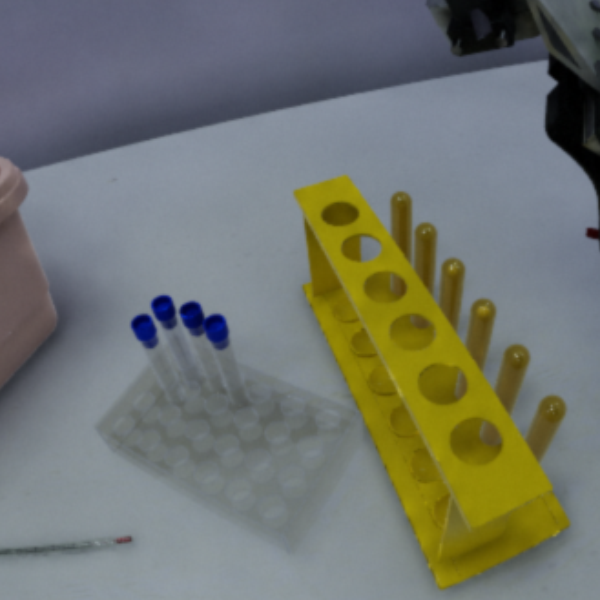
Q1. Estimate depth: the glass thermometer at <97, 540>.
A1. 29.0 cm

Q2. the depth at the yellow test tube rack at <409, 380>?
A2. 24.6 cm

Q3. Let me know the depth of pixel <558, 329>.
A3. 36.3 cm

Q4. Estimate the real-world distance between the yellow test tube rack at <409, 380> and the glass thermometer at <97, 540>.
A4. 19.7 cm

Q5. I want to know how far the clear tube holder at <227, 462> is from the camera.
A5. 29.2 cm

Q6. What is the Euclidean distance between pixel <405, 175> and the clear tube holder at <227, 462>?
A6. 31.6 cm

